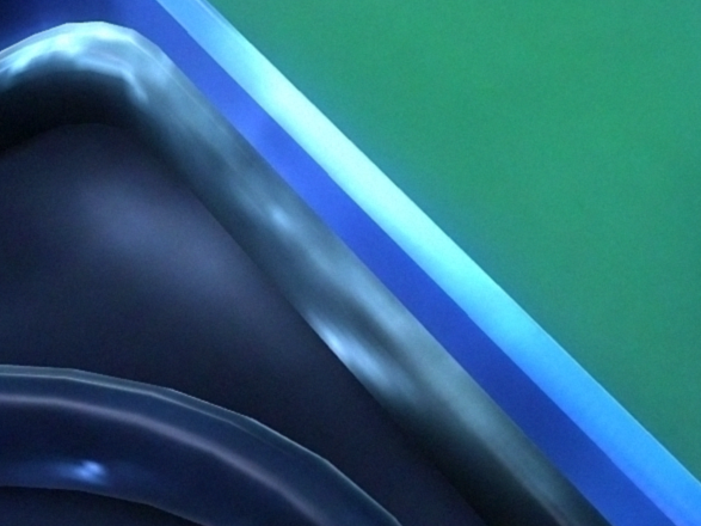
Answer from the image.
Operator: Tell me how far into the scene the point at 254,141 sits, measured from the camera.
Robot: 26.3cm
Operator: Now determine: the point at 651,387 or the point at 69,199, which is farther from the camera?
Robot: the point at 651,387
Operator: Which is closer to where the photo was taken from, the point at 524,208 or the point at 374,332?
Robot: the point at 374,332
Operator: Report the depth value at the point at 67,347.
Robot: 16.1cm
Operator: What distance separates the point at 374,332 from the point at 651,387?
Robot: 15.5cm
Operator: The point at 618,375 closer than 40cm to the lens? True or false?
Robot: true
